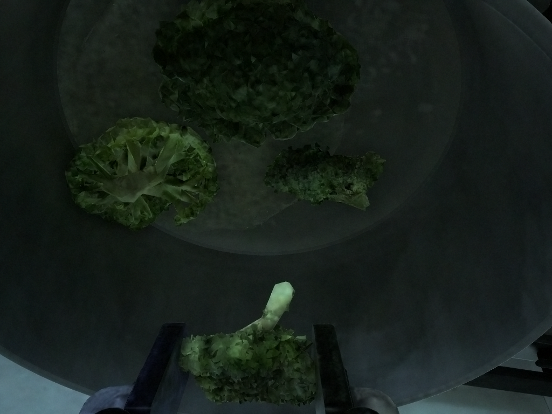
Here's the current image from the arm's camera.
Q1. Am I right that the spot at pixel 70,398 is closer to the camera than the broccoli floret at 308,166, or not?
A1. No

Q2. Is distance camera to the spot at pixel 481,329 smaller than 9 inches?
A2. Yes

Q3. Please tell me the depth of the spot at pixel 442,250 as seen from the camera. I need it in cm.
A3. 20.6 centimetres

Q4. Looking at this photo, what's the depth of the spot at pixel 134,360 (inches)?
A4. 8.0 inches

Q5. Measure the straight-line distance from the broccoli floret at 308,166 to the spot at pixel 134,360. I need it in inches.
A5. 4.6 inches

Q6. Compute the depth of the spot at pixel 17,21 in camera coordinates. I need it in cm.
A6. 14.5 centimetres

